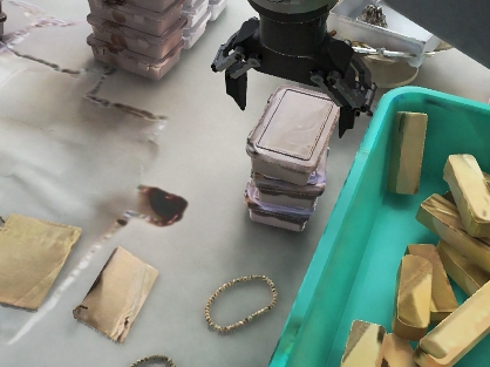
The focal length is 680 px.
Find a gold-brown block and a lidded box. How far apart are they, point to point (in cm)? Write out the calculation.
Gold-brown block: pixel (407, 306), depth ≈ 55.8 cm
Lidded box: pixel (130, 34), depth ≈ 81.3 cm
Gap in the image plane ≈ 37.1 cm
Depth gap = 81.3 − 55.8 = 25.5 cm
Straight-line distance = √(gap in the image plane² + depth gap²) = √(37.1² + 25.5²) = 45.0 cm
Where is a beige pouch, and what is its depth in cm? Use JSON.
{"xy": [32, 249], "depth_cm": 64.3}
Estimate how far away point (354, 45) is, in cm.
74.1
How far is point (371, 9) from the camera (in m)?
0.781
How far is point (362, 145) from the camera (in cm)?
63.1
